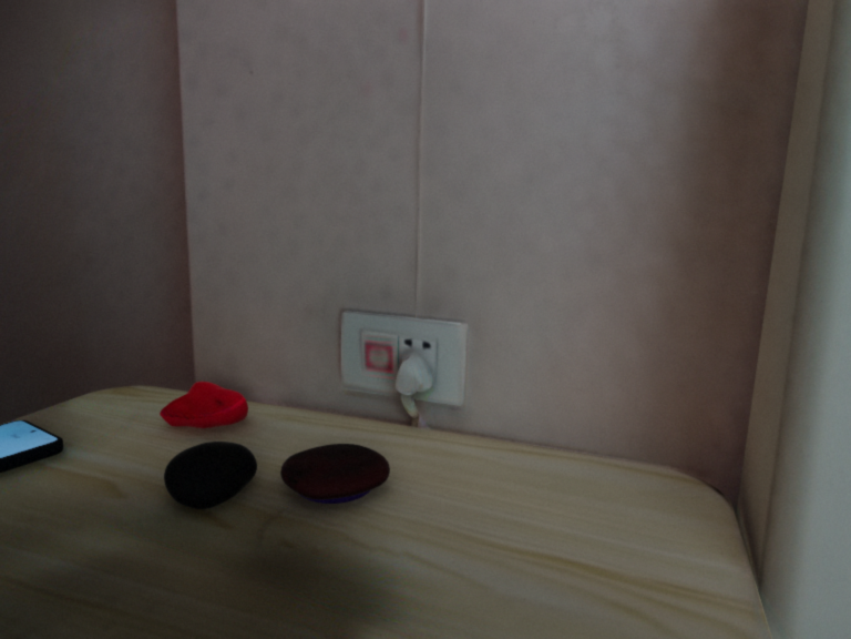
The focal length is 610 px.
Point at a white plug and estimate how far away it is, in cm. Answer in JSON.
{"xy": [417, 376], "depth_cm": 52.3}
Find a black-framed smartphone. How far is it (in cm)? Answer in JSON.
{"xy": [31, 437], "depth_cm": 48.5}
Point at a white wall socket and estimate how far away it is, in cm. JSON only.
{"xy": [371, 356], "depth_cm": 55.6}
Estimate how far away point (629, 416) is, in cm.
49.2
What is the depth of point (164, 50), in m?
0.720
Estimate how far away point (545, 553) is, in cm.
36.8
